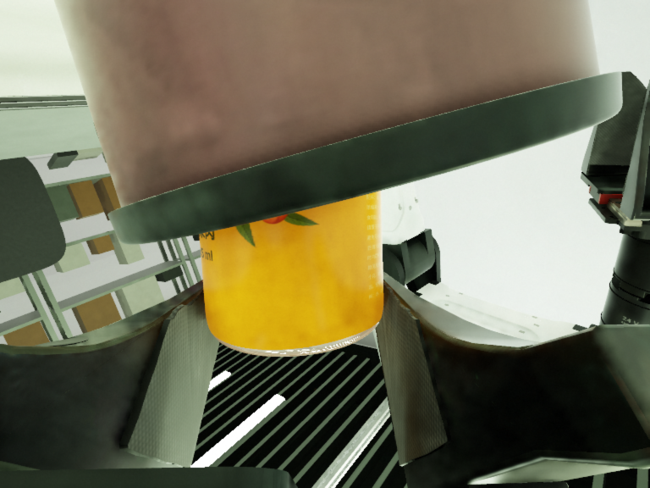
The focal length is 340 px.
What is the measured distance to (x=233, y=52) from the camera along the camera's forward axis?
0.068 meters

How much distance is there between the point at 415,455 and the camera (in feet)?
0.308

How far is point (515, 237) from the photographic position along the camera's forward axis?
2.104ft

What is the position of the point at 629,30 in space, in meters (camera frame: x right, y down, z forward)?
(0.413, -0.290, 0.458)

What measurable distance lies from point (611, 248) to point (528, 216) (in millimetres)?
129

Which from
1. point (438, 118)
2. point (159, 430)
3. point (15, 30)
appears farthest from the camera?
point (15, 30)

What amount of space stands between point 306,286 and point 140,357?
44 mm

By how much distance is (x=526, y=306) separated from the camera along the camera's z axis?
670mm

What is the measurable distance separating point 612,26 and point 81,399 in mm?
684

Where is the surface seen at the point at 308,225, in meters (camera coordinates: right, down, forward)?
(-0.004, -0.005, 0.092)

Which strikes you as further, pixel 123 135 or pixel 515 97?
pixel 123 135

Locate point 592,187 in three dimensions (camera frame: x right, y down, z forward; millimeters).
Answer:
(216, -46, 274)

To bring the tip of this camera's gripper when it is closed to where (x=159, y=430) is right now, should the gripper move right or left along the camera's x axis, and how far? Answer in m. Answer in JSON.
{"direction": "left", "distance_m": 0.031}

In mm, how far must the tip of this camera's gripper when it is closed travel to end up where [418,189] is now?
647

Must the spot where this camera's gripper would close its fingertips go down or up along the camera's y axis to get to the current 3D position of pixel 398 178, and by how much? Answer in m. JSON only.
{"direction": "up", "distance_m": 0.023}

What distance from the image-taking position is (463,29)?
2.63 inches

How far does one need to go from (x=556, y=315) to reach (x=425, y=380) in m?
0.700

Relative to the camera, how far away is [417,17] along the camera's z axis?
0.213 ft

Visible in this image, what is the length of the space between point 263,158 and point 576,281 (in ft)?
2.311

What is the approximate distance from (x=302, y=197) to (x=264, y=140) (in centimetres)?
1.5

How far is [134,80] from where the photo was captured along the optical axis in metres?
0.078

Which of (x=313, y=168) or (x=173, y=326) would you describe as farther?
(x=173, y=326)

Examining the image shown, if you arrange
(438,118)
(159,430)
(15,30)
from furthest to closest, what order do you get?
(15,30)
(159,430)
(438,118)

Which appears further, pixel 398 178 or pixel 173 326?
pixel 173 326

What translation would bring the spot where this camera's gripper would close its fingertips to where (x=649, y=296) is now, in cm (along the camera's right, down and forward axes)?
(25.9, 2.9, 11.6)

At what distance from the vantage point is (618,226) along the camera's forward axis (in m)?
0.535

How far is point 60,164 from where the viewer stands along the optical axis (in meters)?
1.480
